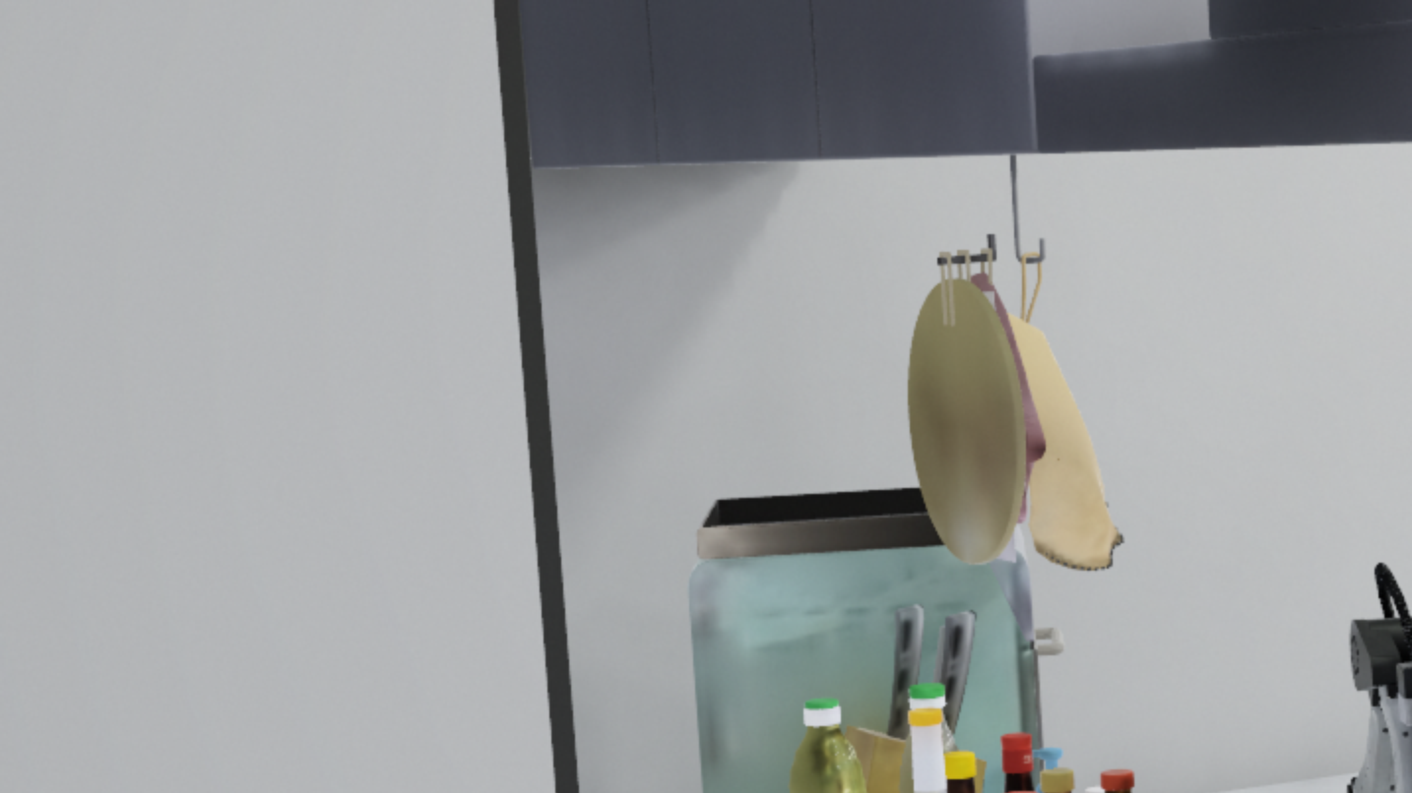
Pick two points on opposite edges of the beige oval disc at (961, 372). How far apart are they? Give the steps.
True size ≈ 24.3 cm
Edges: (949, 251), (981, 564)
Apparent size = √((981 - 949)² + (564 - 251)²) = 315 px
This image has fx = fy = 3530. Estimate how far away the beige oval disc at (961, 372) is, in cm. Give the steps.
Depth = focal length × true size / apparent size = 3530 × 24.3 / 315 = 272.3 cm
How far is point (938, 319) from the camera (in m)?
2.77
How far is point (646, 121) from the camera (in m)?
3.38
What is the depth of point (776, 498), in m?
3.70
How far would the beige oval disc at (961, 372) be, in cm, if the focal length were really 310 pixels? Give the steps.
Depth = focal length × true size / apparent size = 310 × 24.3 / 315 = 23.9 cm
